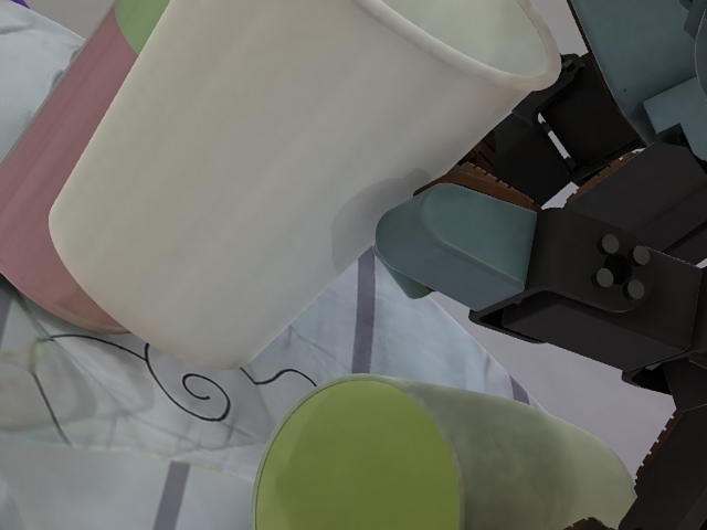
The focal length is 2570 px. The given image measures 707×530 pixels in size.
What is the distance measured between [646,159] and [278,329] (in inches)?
6.09

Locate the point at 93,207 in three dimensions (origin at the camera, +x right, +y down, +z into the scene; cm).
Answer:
(-5.2, -1.2, 51.0)

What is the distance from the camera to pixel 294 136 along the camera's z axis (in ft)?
1.588

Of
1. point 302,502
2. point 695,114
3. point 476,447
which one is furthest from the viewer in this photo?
point 302,502

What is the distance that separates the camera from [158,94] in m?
0.498

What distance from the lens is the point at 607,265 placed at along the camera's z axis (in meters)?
0.493

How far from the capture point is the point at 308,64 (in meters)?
0.477

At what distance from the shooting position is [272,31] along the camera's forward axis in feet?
1.569

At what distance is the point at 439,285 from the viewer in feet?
1.629

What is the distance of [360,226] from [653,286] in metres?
0.058

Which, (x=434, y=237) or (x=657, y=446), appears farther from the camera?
(x=657, y=446)

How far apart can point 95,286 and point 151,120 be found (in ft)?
0.120

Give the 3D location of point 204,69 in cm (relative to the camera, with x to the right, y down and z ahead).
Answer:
(-2.8, -3.7, 48.8)

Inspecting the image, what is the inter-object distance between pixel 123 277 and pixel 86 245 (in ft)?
0.035

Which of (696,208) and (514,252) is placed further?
(696,208)

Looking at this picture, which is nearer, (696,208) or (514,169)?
(696,208)

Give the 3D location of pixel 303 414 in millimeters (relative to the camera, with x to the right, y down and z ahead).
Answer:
(-15, 45, 766)

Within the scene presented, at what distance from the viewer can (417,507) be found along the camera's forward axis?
82.0 centimetres

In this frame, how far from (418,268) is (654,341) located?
0.048m

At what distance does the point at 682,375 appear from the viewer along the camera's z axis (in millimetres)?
517

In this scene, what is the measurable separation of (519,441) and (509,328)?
0.249m

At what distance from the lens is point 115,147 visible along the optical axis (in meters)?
0.507

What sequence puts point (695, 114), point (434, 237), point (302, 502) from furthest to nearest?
point (302, 502) → point (695, 114) → point (434, 237)
